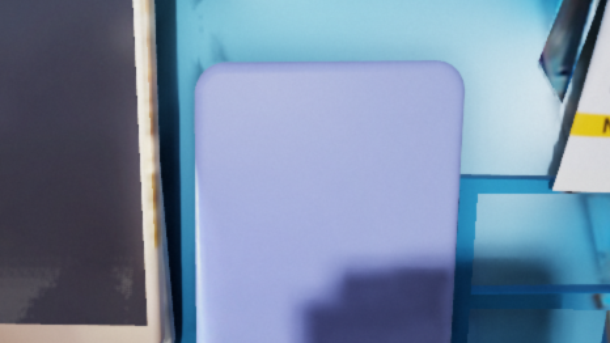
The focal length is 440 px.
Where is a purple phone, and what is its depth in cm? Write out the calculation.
Position in the image: (352, 178)
Endpoints: (196, 324), (451, 324)
Size in pixels = 451 − 196 = 255 px
Actual size ≈ 7.0 cm
Distance from the camera = focal length × actual size ÷ size in pixels = 440 × 7.0 ÷ 255 = 12.1 cm
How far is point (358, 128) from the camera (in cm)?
10.9
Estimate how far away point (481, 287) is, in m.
0.132
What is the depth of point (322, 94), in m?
0.107
